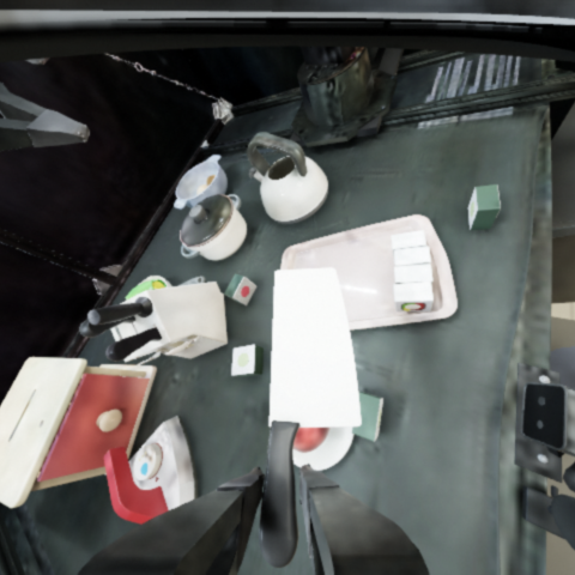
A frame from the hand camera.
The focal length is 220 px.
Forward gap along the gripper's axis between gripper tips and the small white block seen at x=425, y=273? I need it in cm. 11.5cm
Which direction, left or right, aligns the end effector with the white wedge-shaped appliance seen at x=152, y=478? Left
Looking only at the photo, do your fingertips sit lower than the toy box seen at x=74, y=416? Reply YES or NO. YES
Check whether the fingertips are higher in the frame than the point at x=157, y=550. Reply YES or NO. YES
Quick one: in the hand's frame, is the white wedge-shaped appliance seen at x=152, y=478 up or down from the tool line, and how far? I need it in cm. 12.2cm down
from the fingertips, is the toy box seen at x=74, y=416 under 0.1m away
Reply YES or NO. NO
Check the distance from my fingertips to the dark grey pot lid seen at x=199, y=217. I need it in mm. 386mm
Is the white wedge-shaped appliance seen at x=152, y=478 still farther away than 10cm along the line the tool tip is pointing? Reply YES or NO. YES
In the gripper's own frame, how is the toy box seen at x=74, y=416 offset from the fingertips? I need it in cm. 27.1cm to the left, 4.5cm down, 16.8cm forward
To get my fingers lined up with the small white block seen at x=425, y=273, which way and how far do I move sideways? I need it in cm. 14.3cm to the right
